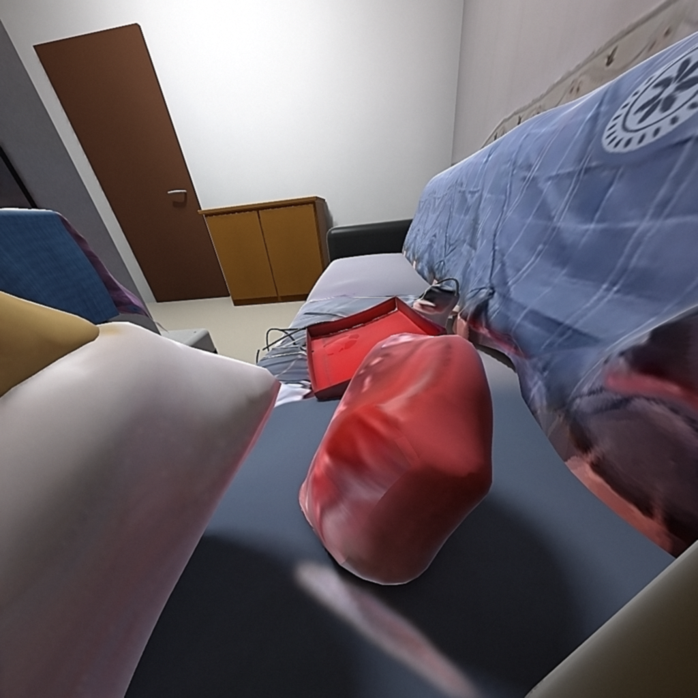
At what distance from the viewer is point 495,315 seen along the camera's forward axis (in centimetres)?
46.7

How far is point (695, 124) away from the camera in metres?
0.25

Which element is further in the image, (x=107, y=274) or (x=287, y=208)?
(x=287, y=208)

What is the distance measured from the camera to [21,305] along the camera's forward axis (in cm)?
7.7

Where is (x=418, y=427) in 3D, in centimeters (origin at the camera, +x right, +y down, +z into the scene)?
(3.6, 4.0, 12.8)

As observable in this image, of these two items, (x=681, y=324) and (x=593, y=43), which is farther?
(x=593, y=43)

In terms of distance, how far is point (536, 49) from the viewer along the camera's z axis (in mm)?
937

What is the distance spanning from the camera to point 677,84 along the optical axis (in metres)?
0.28

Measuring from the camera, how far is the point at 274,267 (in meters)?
2.21

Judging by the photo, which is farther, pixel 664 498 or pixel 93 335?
pixel 664 498

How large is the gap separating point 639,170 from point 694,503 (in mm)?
358

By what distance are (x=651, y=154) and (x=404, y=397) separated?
42.7 cm

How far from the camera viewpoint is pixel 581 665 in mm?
70

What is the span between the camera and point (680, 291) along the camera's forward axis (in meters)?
0.23

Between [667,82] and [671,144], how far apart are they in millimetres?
101

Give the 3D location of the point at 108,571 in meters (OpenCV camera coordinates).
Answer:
(-0.061, 0.056, 0.062)

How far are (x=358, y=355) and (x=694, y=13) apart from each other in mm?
894
